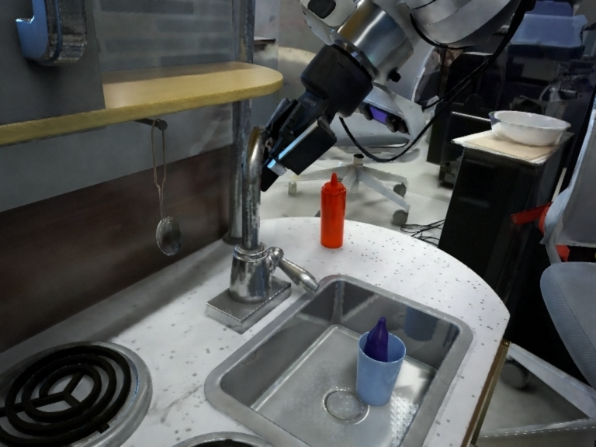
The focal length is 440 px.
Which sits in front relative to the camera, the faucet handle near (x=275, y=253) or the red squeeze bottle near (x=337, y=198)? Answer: the faucet handle
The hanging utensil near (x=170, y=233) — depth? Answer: roughly 0.470 metres
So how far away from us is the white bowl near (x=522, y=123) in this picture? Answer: roughly 1.342 metres
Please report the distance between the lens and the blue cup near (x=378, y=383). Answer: roughly 0.444 metres
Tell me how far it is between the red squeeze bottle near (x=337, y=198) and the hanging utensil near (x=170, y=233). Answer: roughly 0.227 metres
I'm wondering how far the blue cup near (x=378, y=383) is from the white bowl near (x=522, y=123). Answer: roughly 1.182 metres
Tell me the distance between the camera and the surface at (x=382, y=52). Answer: roughly 0.453 metres
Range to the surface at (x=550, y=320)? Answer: roughly 1.144 metres
